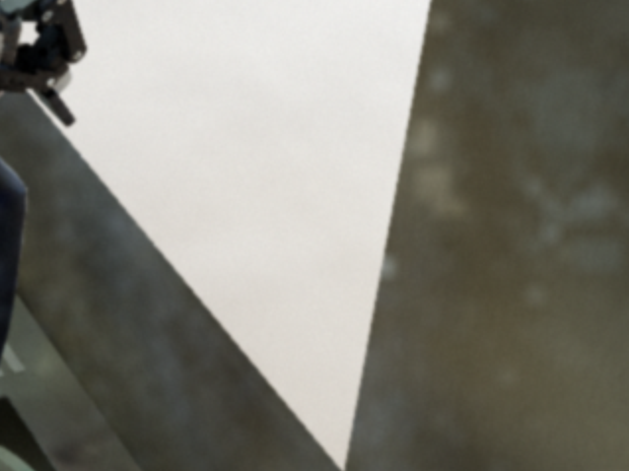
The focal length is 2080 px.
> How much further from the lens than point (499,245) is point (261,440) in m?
roughly 0.269 m
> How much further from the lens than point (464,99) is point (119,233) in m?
roughly 0.365 m
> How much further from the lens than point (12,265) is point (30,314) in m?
roughly 0.393 m
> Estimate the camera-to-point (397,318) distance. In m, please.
roughly 1.017 m
